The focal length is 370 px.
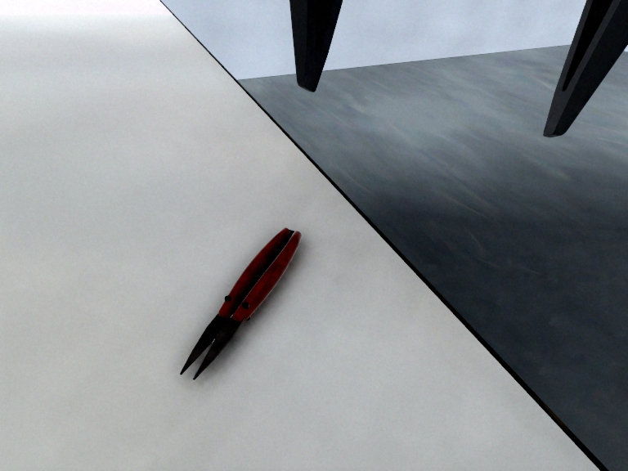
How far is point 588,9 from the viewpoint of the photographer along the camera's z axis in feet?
0.43

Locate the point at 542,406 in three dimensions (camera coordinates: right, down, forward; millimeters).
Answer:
(88, 66, 143)

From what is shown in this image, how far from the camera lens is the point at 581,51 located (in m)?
0.13

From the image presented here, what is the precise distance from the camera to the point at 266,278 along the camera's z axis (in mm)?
174

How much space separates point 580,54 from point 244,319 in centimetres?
16.0

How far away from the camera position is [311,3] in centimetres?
13.2

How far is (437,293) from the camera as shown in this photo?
0.18 meters

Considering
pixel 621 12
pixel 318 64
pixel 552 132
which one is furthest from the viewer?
pixel 318 64

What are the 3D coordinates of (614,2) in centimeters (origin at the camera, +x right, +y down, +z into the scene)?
(8.5, -6.6, 10.4)

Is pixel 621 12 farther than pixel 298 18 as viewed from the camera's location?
No

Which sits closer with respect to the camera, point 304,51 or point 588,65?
point 588,65

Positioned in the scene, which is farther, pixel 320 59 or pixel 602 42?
pixel 320 59

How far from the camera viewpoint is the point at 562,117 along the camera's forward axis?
118mm

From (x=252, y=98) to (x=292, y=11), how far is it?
254mm

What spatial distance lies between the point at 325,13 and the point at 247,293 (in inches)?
4.91

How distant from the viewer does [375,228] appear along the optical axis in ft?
0.73

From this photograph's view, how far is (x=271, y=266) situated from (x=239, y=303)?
0.03m

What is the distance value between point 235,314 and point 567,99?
14.4cm

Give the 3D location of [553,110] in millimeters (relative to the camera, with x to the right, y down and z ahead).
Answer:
(84, -44, 129)

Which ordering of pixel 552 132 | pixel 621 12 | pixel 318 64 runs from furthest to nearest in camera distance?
pixel 318 64
pixel 552 132
pixel 621 12

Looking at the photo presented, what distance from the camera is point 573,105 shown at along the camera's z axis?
0.12 meters

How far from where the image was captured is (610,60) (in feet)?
0.35
